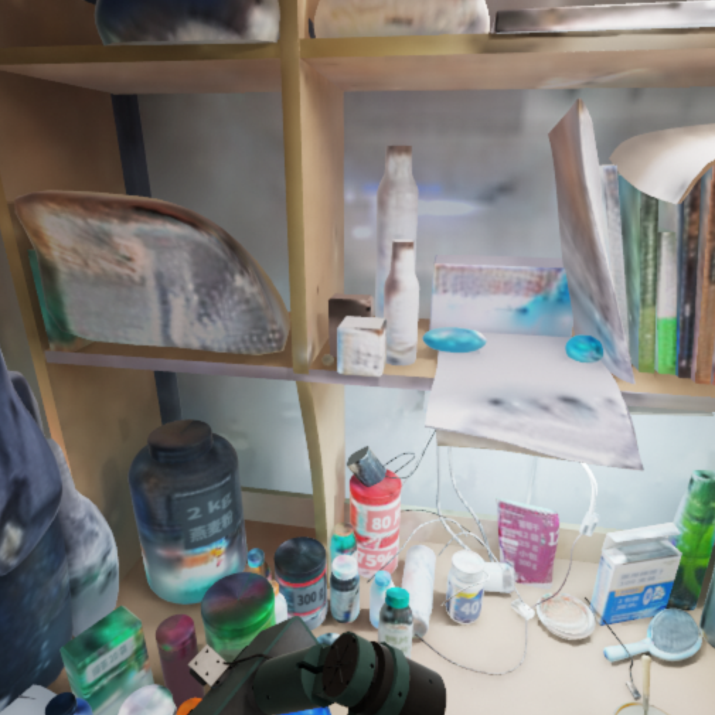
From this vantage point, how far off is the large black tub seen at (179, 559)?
The camera is 0.830 meters from the large black tub seen at (179, 559).
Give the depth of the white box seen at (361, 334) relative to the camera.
Around 0.602 meters.
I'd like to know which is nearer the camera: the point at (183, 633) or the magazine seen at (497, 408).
The magazine seen at (497, 408) sits closer.
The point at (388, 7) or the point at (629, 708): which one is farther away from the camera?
The point at (629, 708) lies farther out.
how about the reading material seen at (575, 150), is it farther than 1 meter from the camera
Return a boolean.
false
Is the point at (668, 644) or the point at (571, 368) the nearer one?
The closer one is the point at (571, 368).
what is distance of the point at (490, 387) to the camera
Roughly 0.576 meters.
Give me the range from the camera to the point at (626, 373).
The depth is 0.600 meters.
